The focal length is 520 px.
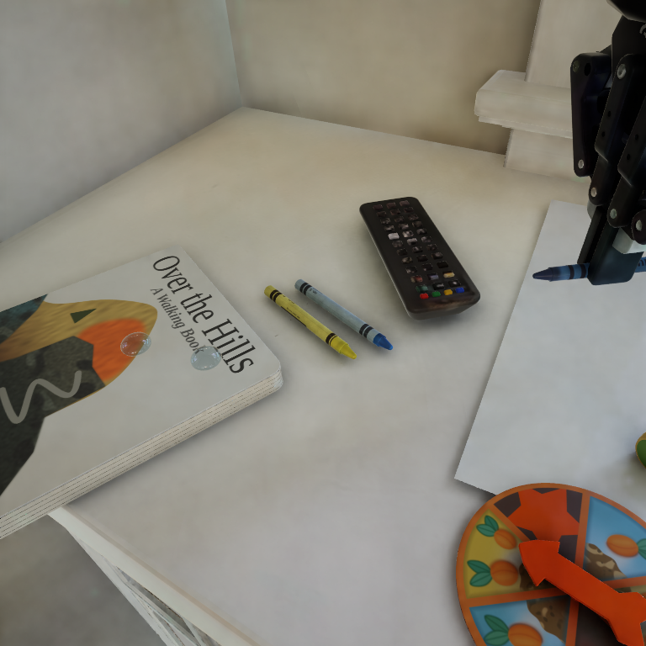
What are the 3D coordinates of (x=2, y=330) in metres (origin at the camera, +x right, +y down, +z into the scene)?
(-0.207, 0.005, 0.337)

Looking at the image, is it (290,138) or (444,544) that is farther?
(290,138)

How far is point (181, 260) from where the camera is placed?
384mm

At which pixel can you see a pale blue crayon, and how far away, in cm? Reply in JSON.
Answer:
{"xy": [332, 309], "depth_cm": 34.8}

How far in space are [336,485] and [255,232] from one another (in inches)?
9.56

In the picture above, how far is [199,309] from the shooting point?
342 millimetres

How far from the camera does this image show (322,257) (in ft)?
1.322

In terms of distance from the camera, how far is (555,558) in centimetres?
21.9

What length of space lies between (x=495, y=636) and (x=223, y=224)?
354 mm

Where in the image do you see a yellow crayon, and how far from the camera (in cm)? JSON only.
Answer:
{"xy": [339, 347], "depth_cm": 32.1}

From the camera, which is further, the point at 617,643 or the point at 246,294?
the point at 246,294

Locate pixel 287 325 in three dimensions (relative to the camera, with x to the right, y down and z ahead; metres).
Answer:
(-0.024, 0.001, 0.349)

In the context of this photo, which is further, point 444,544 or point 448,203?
point 448,203

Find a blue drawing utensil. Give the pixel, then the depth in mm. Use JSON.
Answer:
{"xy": [576, 274], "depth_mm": 275}

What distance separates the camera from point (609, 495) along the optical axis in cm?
24.6

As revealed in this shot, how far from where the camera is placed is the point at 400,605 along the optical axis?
0.716 ft

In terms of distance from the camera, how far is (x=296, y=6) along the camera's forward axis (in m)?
0.531

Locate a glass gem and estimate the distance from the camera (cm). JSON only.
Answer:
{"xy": [211, 354], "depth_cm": 29.9}

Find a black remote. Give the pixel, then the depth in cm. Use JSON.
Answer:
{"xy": [450, 288], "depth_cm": 33.8}

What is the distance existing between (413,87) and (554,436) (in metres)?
0.386

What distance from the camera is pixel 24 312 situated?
0.349 m

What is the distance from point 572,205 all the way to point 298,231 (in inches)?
8.84
